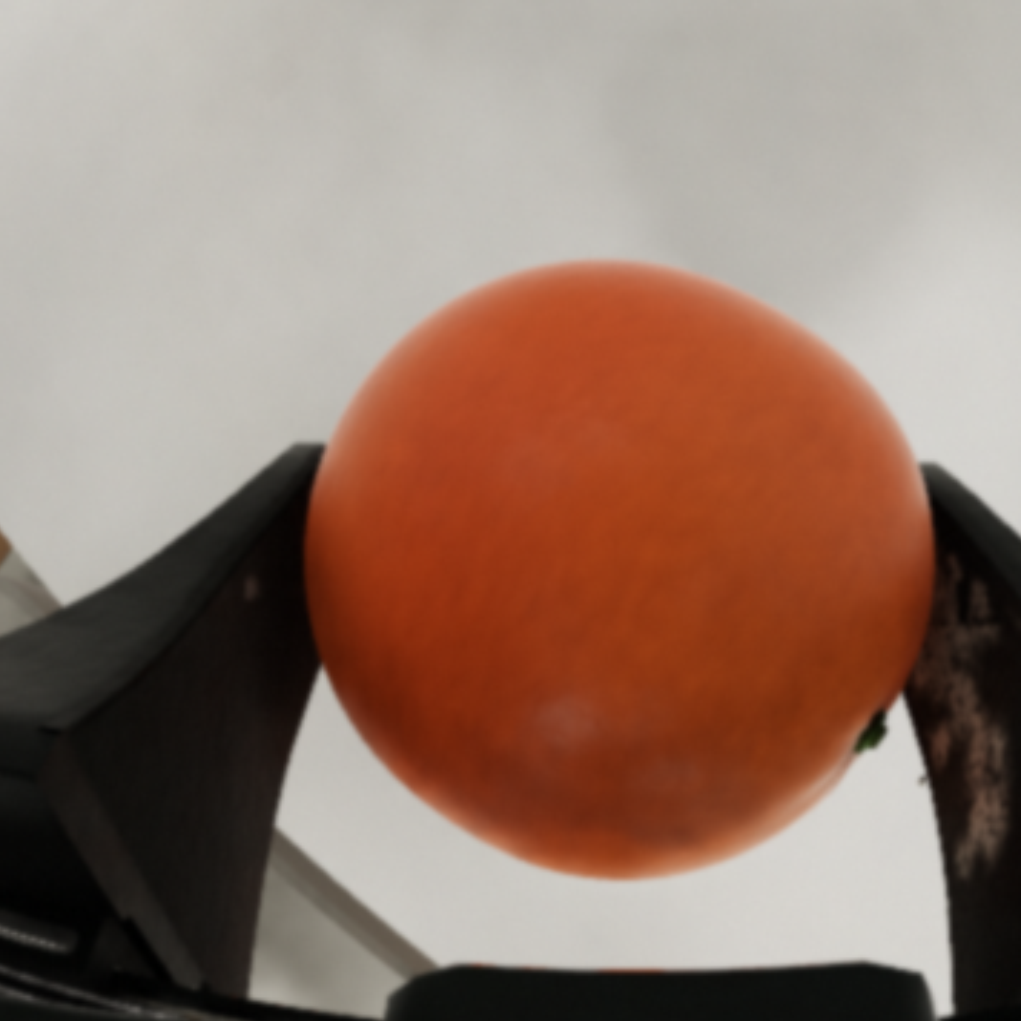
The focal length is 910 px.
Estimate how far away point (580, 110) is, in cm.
22.0
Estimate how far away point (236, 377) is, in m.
0.23
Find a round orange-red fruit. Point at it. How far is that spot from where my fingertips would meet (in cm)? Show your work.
Where the fingertips would meet: at (617, 511), depth: about 12.2 cm
Round orange-red fruit: at (554, 463), depth: about 8.0 cm
Ahead = object depth - fingertip depth = 8.0 - 12.2 = -4.2 cm
Right of the fingertips: about -0.8 cm
Down from the fingertips: about -0.9 cm
Distance = sqrt(ahead^2 + right^2 + down^2) = sqrt((-4.2)^2 + (-0.8)^2 + (-0.9)^2) = 4.4 cm
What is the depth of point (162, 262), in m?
0.23
